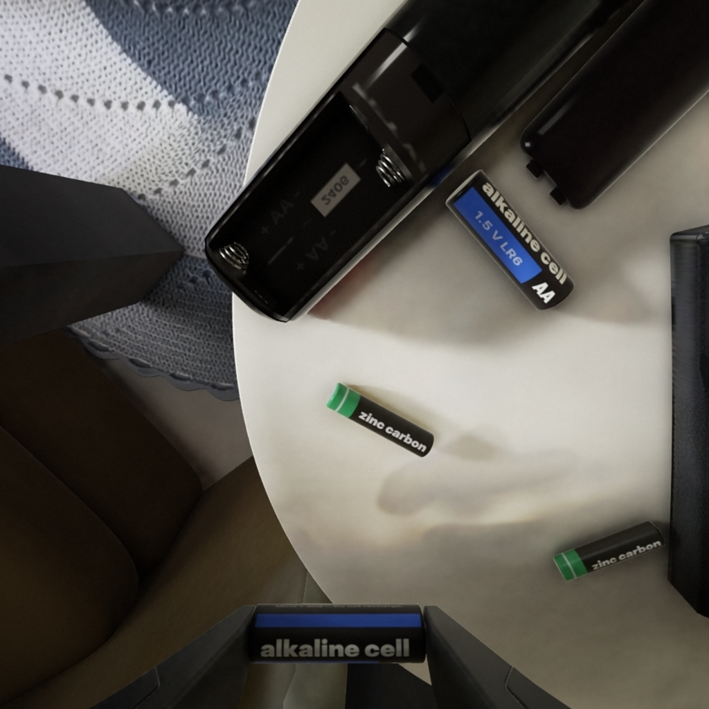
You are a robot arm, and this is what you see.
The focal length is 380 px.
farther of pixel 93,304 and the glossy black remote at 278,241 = pixel 93,304
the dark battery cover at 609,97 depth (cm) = 11
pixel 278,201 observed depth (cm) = 11
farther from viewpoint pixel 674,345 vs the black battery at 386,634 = pixel 674,345
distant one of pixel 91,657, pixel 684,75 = pixel 91,657
